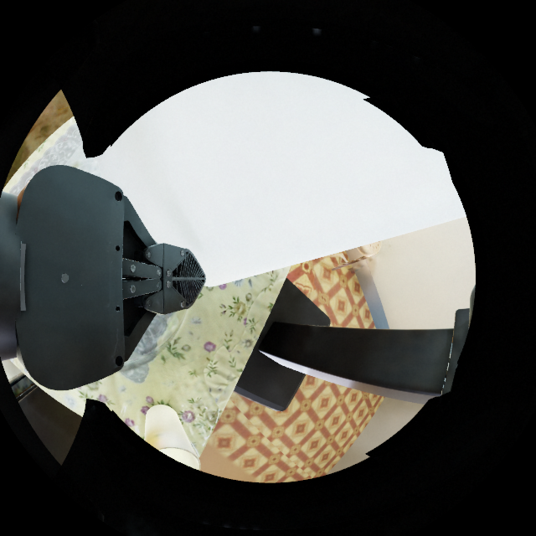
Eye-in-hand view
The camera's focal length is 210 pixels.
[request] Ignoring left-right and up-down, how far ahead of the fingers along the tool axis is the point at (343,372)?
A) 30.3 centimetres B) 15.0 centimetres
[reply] A) 30.3 centimetres
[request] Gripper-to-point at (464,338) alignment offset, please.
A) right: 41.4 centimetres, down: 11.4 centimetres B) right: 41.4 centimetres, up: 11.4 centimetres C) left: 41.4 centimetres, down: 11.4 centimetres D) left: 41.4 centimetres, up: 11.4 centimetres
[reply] A) right: 41.4 centimetres, down: 11.4 centimetres
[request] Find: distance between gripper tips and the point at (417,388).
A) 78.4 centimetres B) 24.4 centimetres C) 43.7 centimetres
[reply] C) 43.7 centimetres
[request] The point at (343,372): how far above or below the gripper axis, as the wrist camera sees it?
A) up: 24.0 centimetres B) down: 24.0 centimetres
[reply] B) down: 24.0 centimetres
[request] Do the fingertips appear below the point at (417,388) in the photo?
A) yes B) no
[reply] B) no
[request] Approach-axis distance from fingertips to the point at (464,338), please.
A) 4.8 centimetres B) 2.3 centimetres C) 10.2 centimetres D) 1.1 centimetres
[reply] C) 10.2 centimetres
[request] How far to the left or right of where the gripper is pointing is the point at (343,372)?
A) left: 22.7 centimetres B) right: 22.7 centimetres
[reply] B) right: 22.7 centimetres
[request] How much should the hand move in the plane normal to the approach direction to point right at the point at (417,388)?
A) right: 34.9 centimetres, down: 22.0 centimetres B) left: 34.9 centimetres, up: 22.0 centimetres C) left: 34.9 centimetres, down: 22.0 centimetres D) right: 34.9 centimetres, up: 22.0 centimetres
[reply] A) right: 34.9 centimetres, down: 22.0 centimetres
